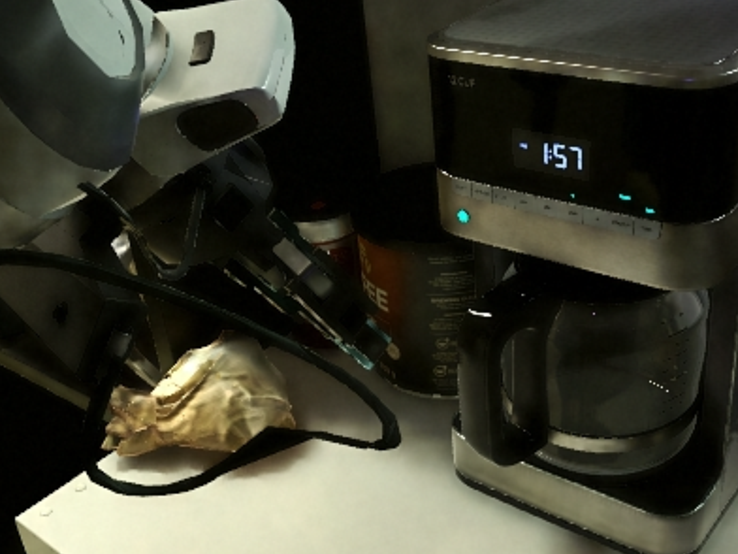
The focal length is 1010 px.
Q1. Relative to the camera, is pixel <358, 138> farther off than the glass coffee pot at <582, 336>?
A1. yep

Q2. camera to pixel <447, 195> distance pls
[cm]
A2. 70cm

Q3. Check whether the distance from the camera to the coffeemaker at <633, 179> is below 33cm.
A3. nope

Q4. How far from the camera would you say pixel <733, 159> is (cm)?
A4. 58cm

